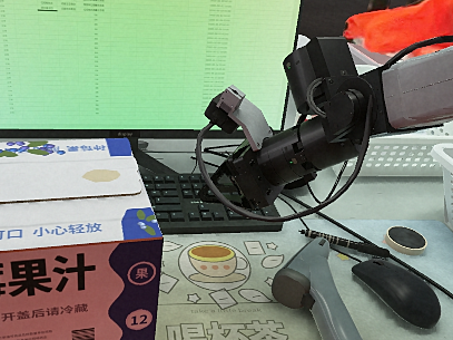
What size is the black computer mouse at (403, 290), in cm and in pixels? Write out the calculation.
True size ≈ 11.4 cm
Opposite edges: (369, 259), (437, 322)
Apparent size = √((437 − 369)² + (322 − 259)²) = 93 px
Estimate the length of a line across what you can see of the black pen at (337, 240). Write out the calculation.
True size ≈ 13.3 cm
Opposite edges: (298, 231), (389, 254)
Apparent size = √((389 − 298)² + (254 − 231)²) = 94 px
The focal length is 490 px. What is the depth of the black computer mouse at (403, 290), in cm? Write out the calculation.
Distance = focal length × true size ÷ apparent size = 490 × 11.4 ÷ 93 = 60.1 cm
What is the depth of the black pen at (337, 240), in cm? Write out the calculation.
Distance = focal length × true size ÷ apparent size = 490 × 13.3 ÷ 94 = 69.3 cm
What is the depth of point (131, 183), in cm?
47.8
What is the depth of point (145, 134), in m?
0.808
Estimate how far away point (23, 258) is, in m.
0.392
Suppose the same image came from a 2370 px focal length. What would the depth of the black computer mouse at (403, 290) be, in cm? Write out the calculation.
Distance = focal length × true size ÷ apparent size = 2370 × 11.4 ÷ 93 = 290.5 cm
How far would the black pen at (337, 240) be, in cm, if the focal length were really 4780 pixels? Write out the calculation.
Distance = focal length × true size ÷ apparent size = 4780 × 13.3 ÷ 94 = 676.3 cm
